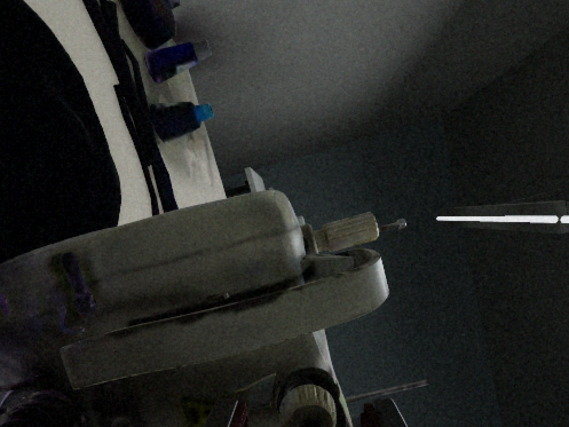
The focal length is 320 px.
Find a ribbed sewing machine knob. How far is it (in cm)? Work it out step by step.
Position in the image: (339, 230)
Opposite edges: (337, 220), (343, 249)
Span in the image = sqrt((343 - 337)^2 + (249 - 220)^2) = 30 px
Real span: about 1.3 cm
Depth = focal length * real span / span in the image = 320 * 1.3 / 30 = 13.9 cm
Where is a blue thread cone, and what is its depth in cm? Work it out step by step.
Position in the image: (180, 62)
Opposite edges: (147, 70), (206, 41)
Span in the image = sqrt((206 - 147)^2 + (70 - 41)^2) = 66 px
Real span: about 13.1 cm
Depth = focal length * real span / span in the image = 320 * 13.1 / 66 = 63.5 cm
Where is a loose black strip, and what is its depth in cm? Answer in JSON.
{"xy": [143, 159], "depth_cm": 50.1}
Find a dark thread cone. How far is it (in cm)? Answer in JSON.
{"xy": [167, 127], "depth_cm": 58.8}
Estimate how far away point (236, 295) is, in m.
0.101
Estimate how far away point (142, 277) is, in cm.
9.6
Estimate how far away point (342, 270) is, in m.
0.109
